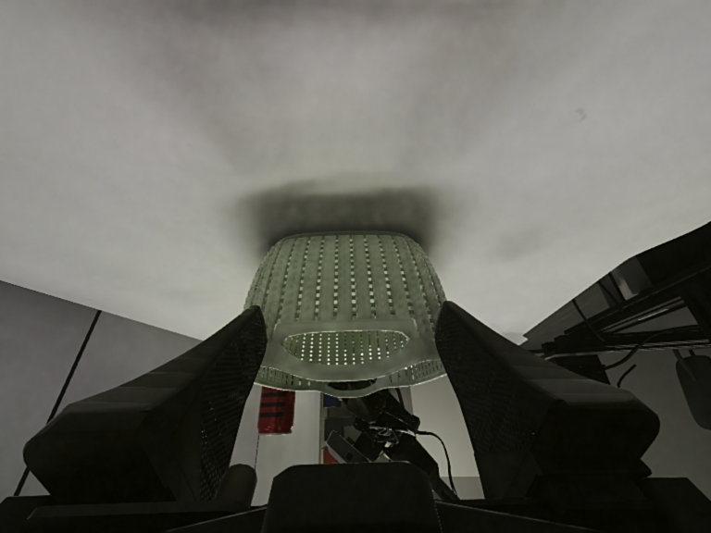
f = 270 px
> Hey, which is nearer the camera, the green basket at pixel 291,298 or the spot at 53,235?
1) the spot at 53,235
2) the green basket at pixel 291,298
2
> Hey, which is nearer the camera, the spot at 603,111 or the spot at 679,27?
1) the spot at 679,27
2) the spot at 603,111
1
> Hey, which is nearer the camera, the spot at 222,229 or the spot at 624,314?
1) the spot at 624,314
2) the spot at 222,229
2
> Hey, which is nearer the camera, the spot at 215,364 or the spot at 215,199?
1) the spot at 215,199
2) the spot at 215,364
2
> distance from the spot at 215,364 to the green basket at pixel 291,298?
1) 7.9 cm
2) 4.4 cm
1
